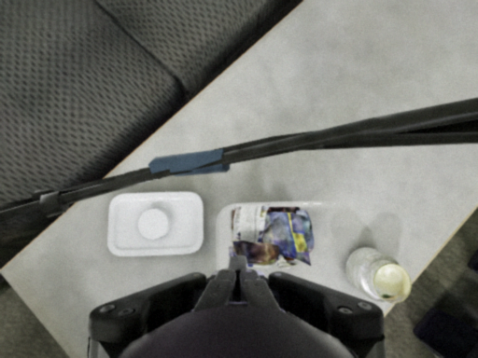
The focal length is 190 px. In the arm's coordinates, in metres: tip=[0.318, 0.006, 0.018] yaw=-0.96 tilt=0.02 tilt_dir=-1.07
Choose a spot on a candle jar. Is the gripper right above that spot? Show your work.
Candle jar: at (397, 287)
Spot straight below the gripper: (237, 242)
Offset right in the image ≈ 0.260 m
Offset up in the image ≈ -0.079 m
Image right, in the arm's axes = (cos(yaw), sin(yaw)) = (cos(-0.96), sin(-0.96)) = (0.574, -0.819)
Image up, in the arm's axes = (-sin(yaw), cos(yaw)) = (0.819, 0.574)
Move = offset right × image right + offset up × image up = 0.260 × (0.574, -0.819) + (-0.079) × (0.819, 0.574) = (0.085, -0.258) m
Goal = tip + move = (0.318, 0.006) + (0.085, -0.258) = (0.403, -0.252) m
Length of the move = √(0.085² + (-0.258)²) = 0.272 m
Lined up (within 0.02 m)? 0.272 ≥ 0.02, so no
